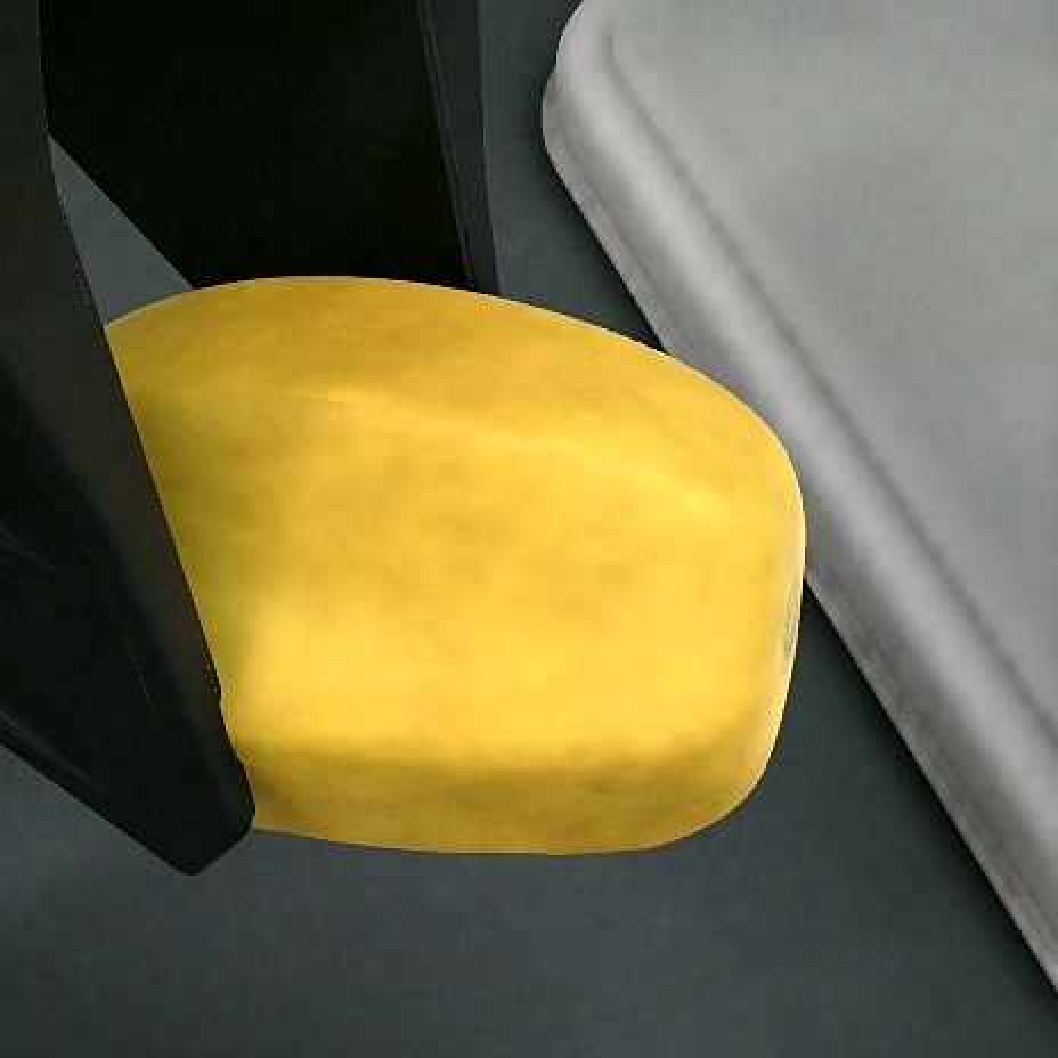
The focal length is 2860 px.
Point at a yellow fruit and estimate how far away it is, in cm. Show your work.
Pixel: (448, 484)
Opposite edges: (445, 852), (457, 289)
Apparent span = √((457 − 445)² + (852 − 289)²) = 563 px
Physical span ≈ 5.3 cm
Depth = focal length × physical span / apparent span = 2860 × 5.3 / 563 = 26.9 cm
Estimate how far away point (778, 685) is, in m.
0.26
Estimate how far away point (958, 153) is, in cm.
43.2
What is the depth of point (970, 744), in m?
0.37
